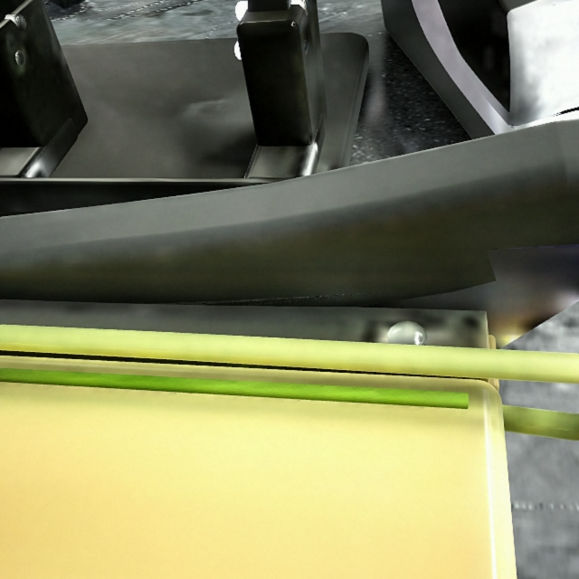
Estimate the distance from the camera to pixel (12,336). Give it in centimeters.
Answer:
Roughly 13 cm.
what's the real distance pixel (412,401) to pixel (54,63)
Give it in centimeters.
Answer:
Roughly 22 cm in a straight line.
Need the camera-distance difference: pixel (158,42) minus pixel (113,241). Give it in centimeters.
Answer:
It's 21 cm farther away.
What depth does the camera see pixel (407,564) at in centimeters?
Answer:
It's 10 cm away.
